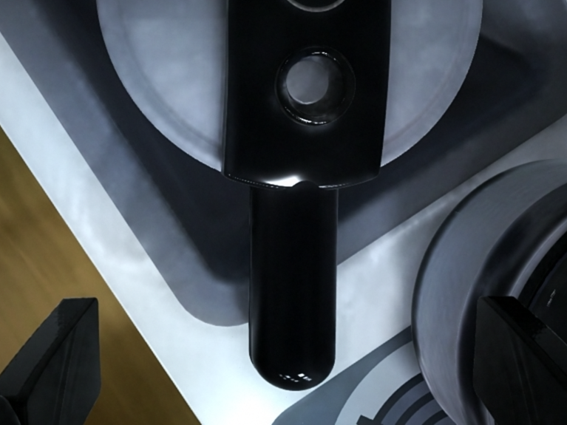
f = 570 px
What two moves in the plane normal to the approach direction would put the TCP in line with the grey pot at (523, 194)? Round it. Answer in a sentence.
Lining the jaws up with the grey pot at (523, 194) requires a translation of 8 cm to the right and 1 cm up.
how much sideways and how much vertical for the gripper to target point (386, 113)
Round it. Answer in a sentence.
The alignment correction needed for point (386, 113) in the gripper frame is 4 cm to the right and 4 cm up.
Moving forward 20 cm along where it's aimed, does the hand stay short of the grey pot at (523, 194)? Write 1 for yes and 0 for no.
0
please estimate depth for point (386, 113)
Round it. Answer in a sentence.
From where the picture was taken, point (386, 113) is about 19 cm away.
